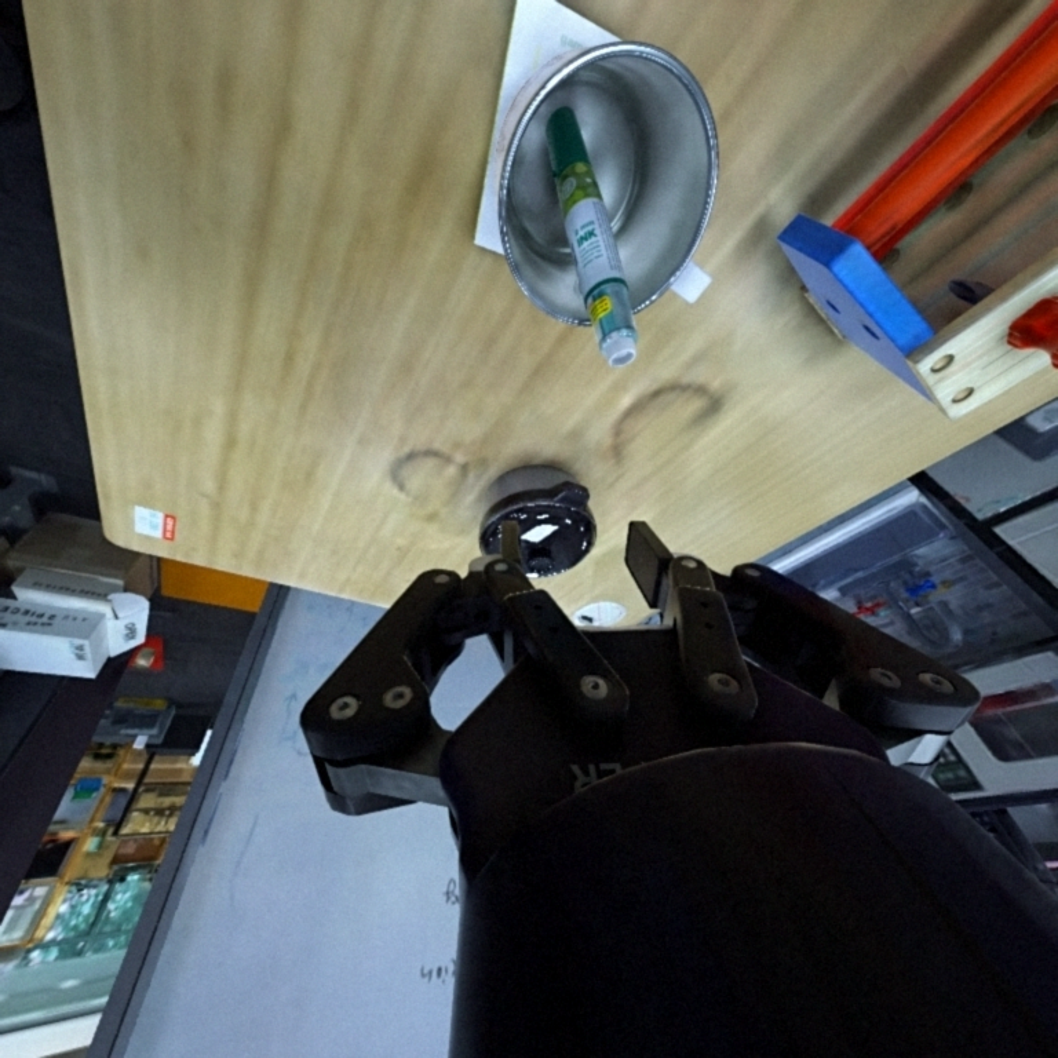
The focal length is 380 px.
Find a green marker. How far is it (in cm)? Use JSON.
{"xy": [590, 252], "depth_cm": 17.5}
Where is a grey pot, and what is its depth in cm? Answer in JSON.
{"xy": [524, 478], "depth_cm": 38.2}
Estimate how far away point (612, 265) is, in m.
0.172
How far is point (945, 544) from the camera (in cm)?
70.1
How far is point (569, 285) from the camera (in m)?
0.219
